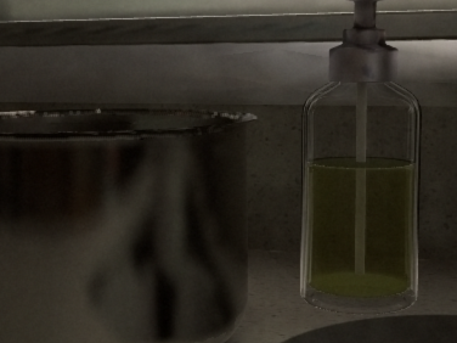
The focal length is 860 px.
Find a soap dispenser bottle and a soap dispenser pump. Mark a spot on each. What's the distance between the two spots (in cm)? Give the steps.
Soap dispenser bottle: pixel (366, 226), depth ≈ 46.4 cm
Soap dispenser pump: pixel (355, 55), depth ≈ 47.0 cm
Gap across the image ≈ 9.3 cm
Depth gap = 47.0 - 46.4 = 0.6 cm
Total distance = sqrt(gap across the image^2 + depth gap^2) = sqrt(9.3^2 + 0.6^2) = 9.3 cm
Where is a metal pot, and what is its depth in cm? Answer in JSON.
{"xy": [77, 281], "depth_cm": 35.7}
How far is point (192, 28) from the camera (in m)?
0.608
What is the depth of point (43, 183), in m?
0.352
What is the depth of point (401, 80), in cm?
59.9
